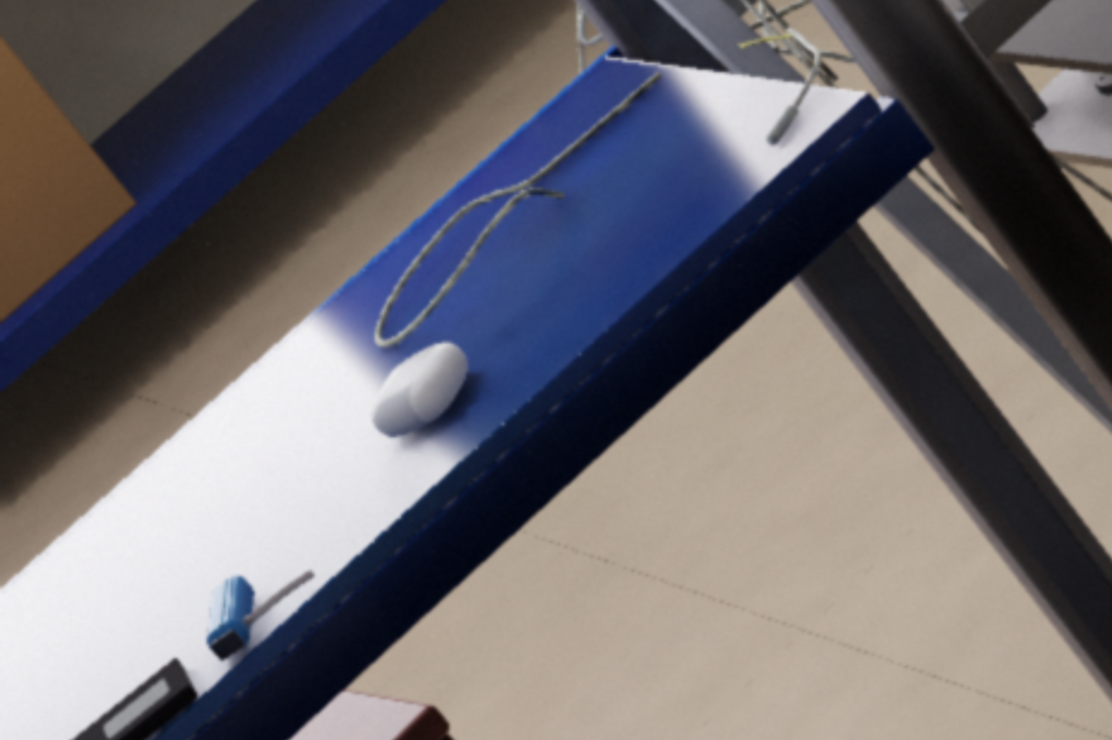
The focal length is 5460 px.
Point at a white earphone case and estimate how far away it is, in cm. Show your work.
Location: (411, 392)
Endpoints: (379, 431), (460, 349)
Apparent size = √((460 - 379)² + (431 - 349)²) = 115 px
Physical size ≈ 6.4 cm
Depth = focal length × physical size / apparent size = 5460 × 6.4 / 115 = 303.9 cm
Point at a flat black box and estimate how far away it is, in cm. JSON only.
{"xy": [142, 709], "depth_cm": 287.8}
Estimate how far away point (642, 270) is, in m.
2.98
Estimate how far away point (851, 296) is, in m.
3.45
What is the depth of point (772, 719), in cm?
422.8
